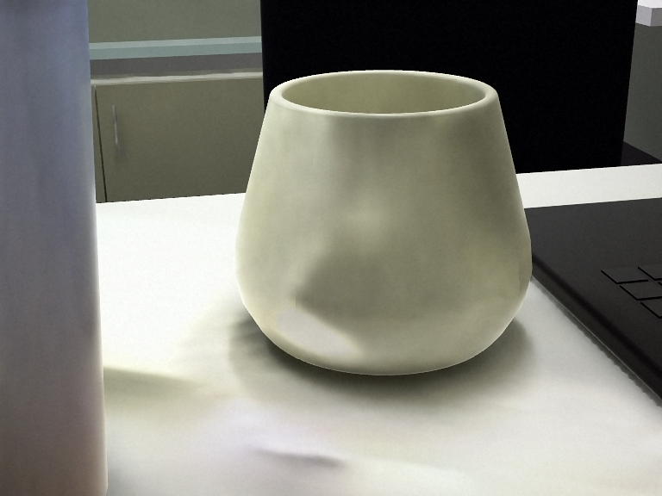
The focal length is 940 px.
<question>Planning a pinch grasp on the cream container located at (x=362, y=170): how wide is it?</question>
<answer>0.111 m</answer>
